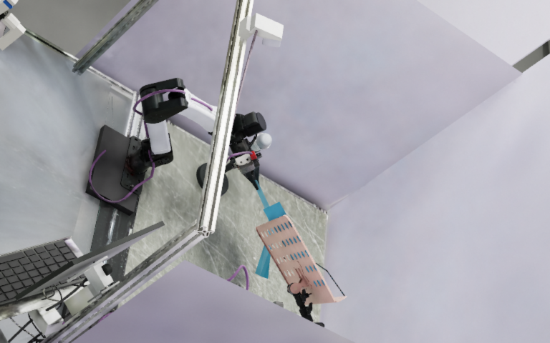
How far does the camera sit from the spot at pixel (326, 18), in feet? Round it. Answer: 13
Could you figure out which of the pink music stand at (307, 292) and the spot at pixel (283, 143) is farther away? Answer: spot at pixel (283, 143)
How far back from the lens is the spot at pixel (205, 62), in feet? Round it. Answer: 13
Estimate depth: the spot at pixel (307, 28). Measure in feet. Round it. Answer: 13
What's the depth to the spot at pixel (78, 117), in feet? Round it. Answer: 13
